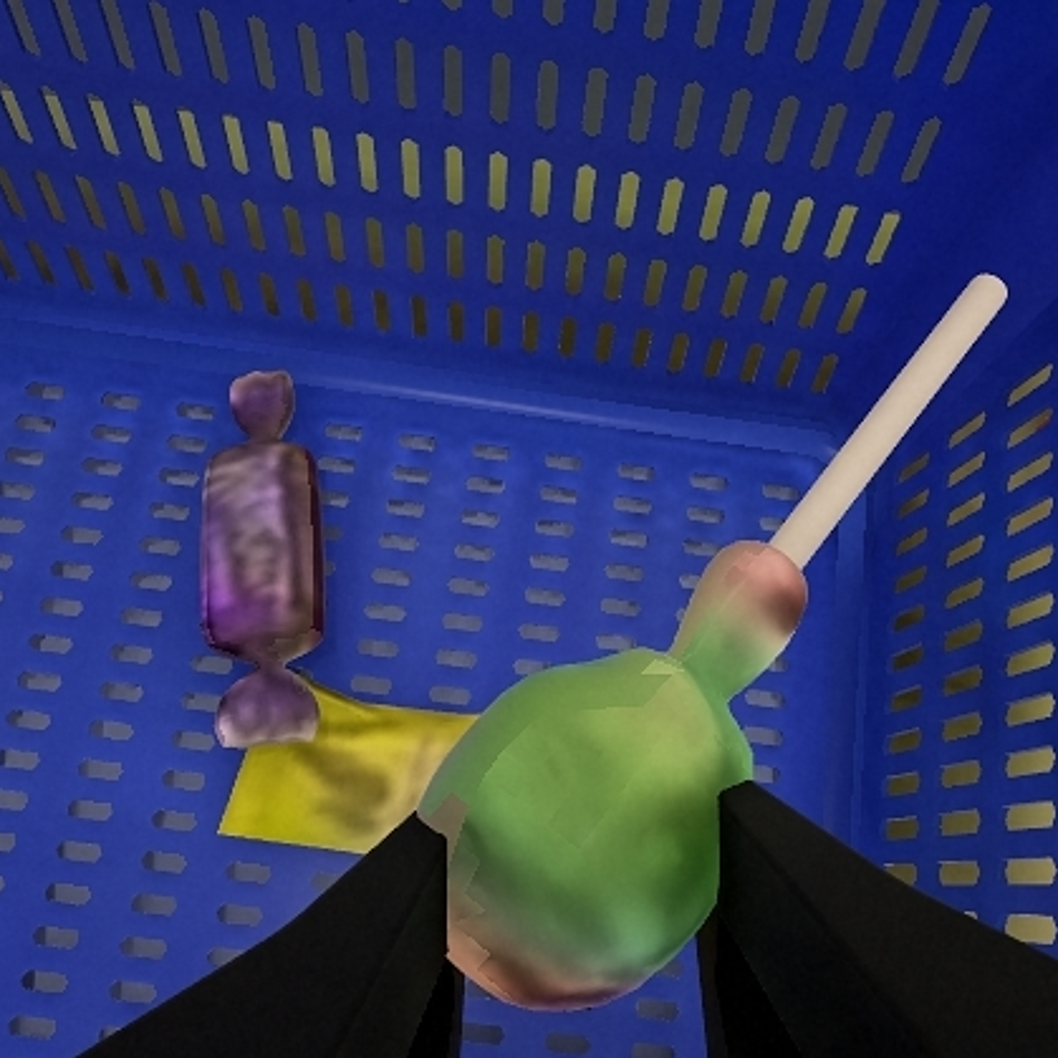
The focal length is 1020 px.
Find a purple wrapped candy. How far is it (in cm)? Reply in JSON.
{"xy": [246, 518], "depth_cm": 19.8}
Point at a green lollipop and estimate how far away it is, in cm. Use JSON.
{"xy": [607, 902], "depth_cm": 7.7}
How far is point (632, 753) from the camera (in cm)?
7.9
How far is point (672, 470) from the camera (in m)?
0.23
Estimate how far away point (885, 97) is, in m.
0.16
